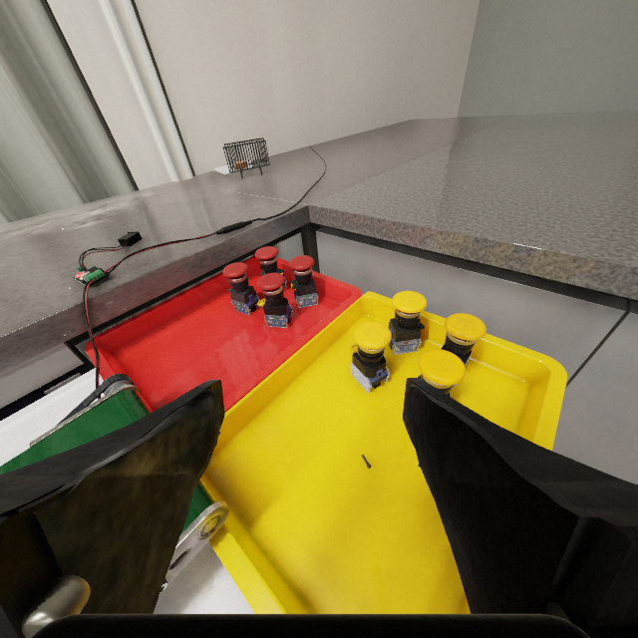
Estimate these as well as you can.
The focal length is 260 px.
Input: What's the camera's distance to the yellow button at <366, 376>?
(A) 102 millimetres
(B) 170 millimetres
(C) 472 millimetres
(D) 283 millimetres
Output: D
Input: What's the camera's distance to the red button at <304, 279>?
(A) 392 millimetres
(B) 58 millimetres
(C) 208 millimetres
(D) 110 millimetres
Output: A
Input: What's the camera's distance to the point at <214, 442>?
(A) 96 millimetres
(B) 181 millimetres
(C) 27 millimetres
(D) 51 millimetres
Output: A
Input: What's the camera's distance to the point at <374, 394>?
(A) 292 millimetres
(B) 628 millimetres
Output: A
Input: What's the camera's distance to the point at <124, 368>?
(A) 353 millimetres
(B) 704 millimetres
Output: A
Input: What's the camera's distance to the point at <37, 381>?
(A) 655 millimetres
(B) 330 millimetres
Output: B
